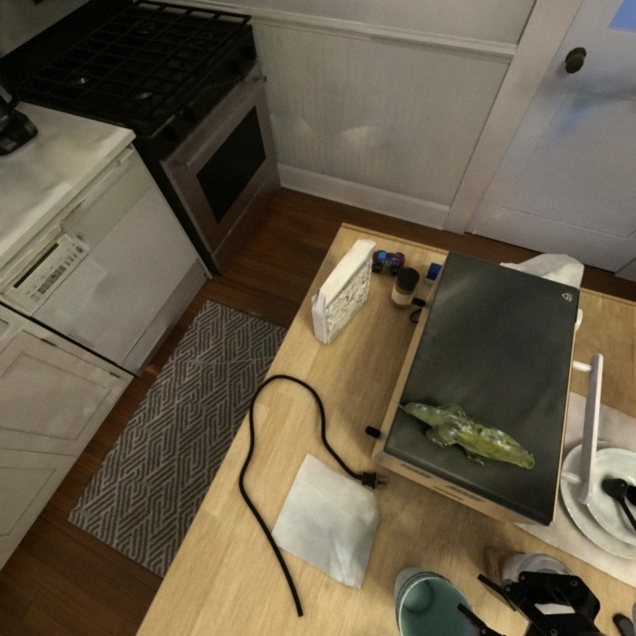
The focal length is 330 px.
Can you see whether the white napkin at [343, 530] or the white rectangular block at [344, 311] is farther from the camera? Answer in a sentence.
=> The white rectangular block is more distant.
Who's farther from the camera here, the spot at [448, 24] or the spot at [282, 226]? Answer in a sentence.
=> The spot at [282, 226] sits farther back.
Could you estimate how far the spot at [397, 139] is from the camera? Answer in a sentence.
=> It's about 5.4 feet away.
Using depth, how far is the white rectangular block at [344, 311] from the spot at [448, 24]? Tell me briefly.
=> Best guess: 4.1 feet.
